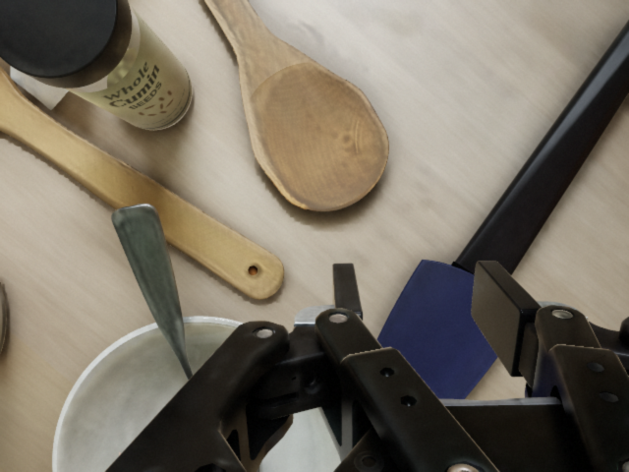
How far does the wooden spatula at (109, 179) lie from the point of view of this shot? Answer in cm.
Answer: 28.0 cm
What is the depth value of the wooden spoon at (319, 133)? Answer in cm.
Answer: 28.0 cm
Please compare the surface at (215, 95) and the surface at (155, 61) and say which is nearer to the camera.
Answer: the surface at (155, 61)
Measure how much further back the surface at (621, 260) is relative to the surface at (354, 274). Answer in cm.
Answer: 13.1 cm
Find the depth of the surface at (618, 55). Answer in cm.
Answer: 26.6 cm
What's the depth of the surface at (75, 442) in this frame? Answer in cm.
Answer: 24.6 cm
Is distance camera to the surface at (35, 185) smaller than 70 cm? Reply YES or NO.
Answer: YES
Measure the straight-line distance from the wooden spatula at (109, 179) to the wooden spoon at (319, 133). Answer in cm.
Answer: 12.5 cm
